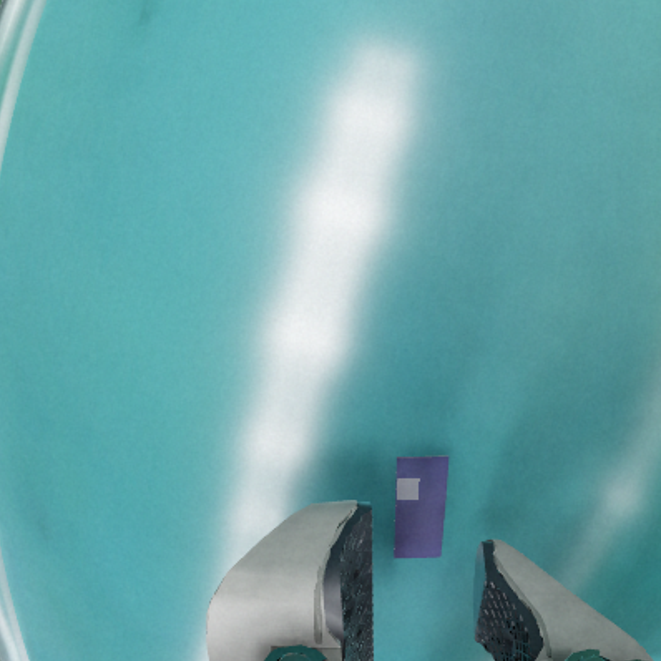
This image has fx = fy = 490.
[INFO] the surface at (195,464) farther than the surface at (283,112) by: 28mm.
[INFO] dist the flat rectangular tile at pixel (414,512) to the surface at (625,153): 99mm.
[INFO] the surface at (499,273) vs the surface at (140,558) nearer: The surface at (499,273).
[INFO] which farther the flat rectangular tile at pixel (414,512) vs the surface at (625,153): The flat rectangular tile at pixel (414,512).
